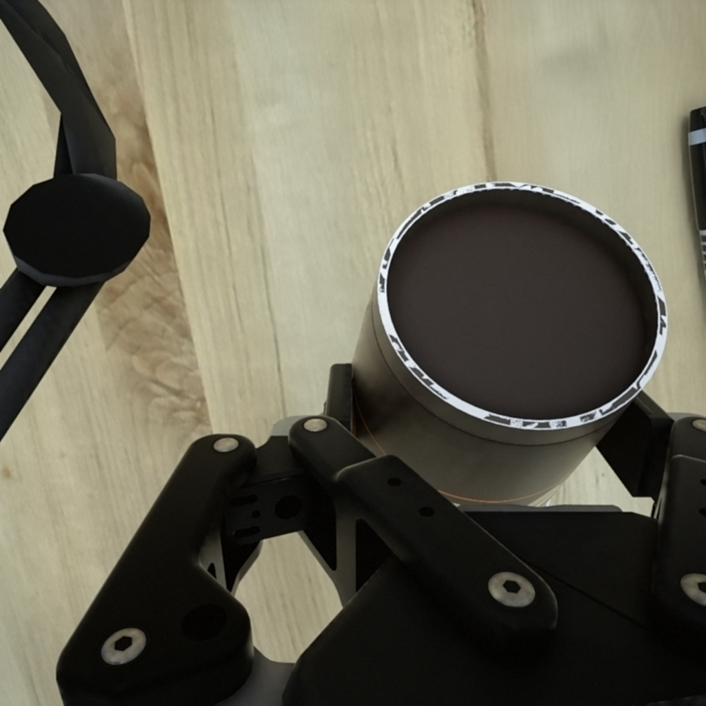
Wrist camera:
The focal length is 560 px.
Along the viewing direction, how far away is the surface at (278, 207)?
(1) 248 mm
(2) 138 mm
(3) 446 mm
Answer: 1
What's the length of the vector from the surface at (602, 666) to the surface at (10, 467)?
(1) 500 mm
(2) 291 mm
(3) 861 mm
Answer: 2
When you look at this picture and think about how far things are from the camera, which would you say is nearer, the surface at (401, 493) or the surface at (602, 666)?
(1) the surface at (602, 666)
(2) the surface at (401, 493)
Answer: 1
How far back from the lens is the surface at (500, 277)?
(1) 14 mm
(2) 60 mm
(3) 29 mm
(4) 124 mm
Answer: 4
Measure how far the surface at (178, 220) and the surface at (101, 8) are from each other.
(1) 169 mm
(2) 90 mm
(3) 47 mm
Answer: 2
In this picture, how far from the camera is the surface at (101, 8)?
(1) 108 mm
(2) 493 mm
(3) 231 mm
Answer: 3
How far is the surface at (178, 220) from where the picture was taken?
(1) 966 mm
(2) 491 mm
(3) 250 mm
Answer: 3
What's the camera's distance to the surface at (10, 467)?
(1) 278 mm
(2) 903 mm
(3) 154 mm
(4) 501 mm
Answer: 1
